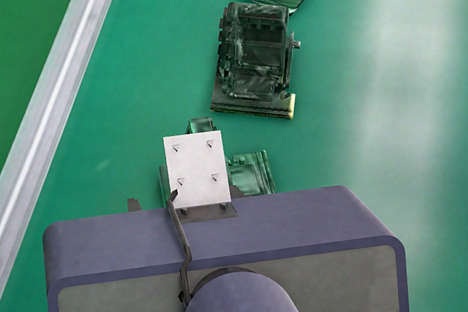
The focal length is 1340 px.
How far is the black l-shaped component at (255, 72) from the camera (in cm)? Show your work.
Physical size ≈ 7.4 cm
Edge pixels: (251, 115), (262, 5)
Apparent size = √((262 - 251)² + (115 - 5)²) = 111 px
Distance from the camera = focal length · physical size / apparent size = 1340 · 7.4 / 111 = 89.3 cm
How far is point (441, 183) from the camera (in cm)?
86.1
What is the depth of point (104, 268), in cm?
55.1
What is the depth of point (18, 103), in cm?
91.7
